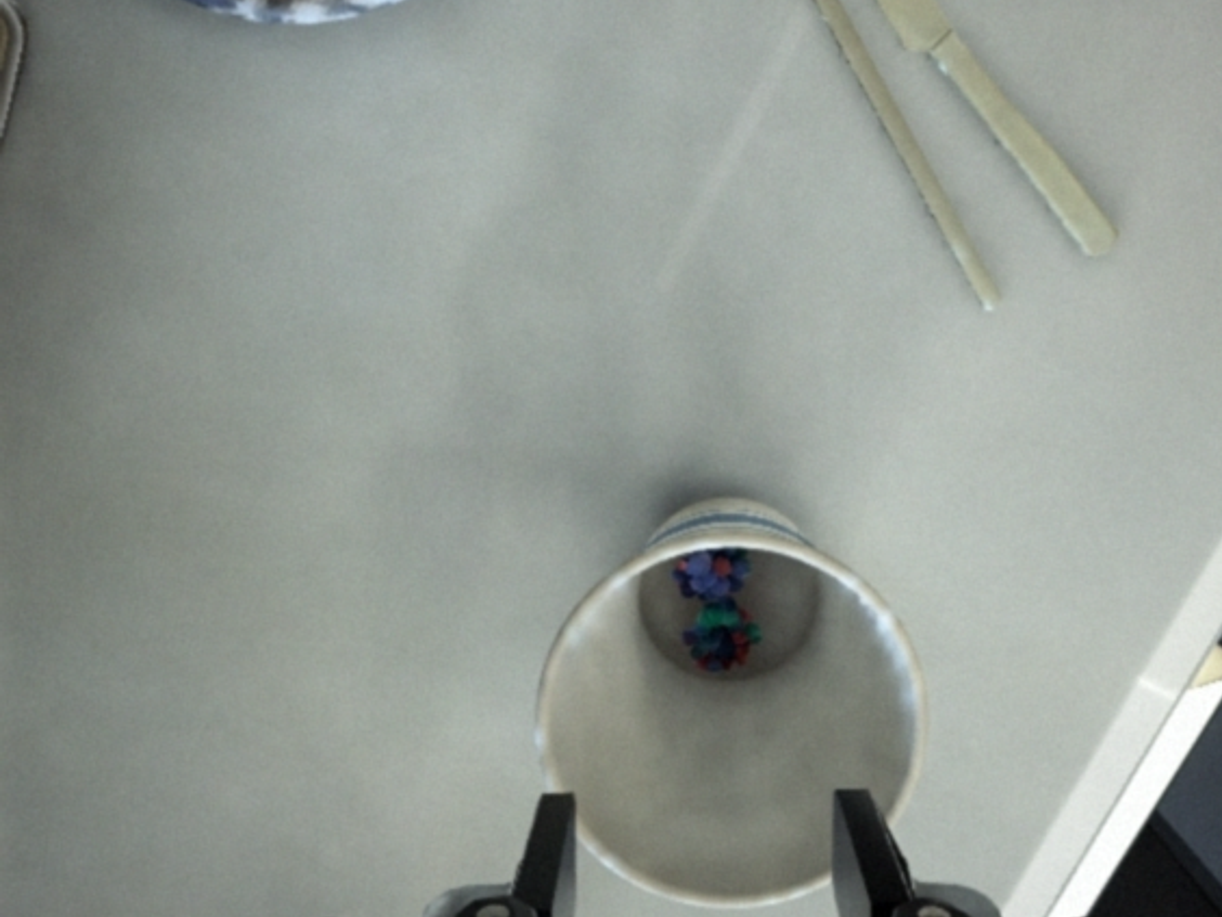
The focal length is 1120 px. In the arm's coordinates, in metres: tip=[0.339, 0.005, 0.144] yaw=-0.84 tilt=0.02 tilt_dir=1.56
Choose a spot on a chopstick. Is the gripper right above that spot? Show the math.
Chopstick: at (939, 198)
Spot straight below the gripper: (710, 599)
Error right in the picture: about 0.070 m
Error up in the picture: about 0.121 m
Picture right, in the arm's axes = (cos(yaw), sin(yaw)) = (cos(-0.84), sin(-0.84)) = (0.667, -0.745)
Picture up, in the arm's axes = (-sin(yaw), cos(yaw)) = (0.745, 0.667)
Move = error right * picture right + error up * picture up = 0.070 * (0.667, -0.745) + 0.121 * (0.745, 0.667) = (0.137, 0.029) m
Target = tip + move = (0.339, 0.005) + (0.137, 0.029) = (0.476, 0.034) m
Distance to move = sqrt(0.137^2 + 0.029^2) = 0.140 m
Lined up (within 0.02 m)? 0.140 >= 0.02, so no
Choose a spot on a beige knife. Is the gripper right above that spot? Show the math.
Beige knife: at (919, 27)
Spot straight below the gripper: (710, 599)
Error right in the picture: about 0.063 m
Error up in the picture: about 0.173 m
Picture right, in the arm's axes = (cos(yaw), sin(yaw)) = (cos(-0.84), sin(-0.84)) = (0.667, -0.745)
Picture up, in the arm's axes = (-sin(yaw), cos(yaw)) = (0.745, 0.667)
Move = error right * picture right + error up * picture up = 0.063 * (0.667, -0.745) + 0.173 * (0.745, 0.667) = (0.171, 0.068) m
Target = tip + move = (0.339, 0.005) + (0.171, 0.068) = (0.510, 0.073) m
Distance to move = sqrt(0.171^2 + 0.068^2) = 0.184 m
Lined up (within 0.02 m)? 0.184 >= 0.02, so no
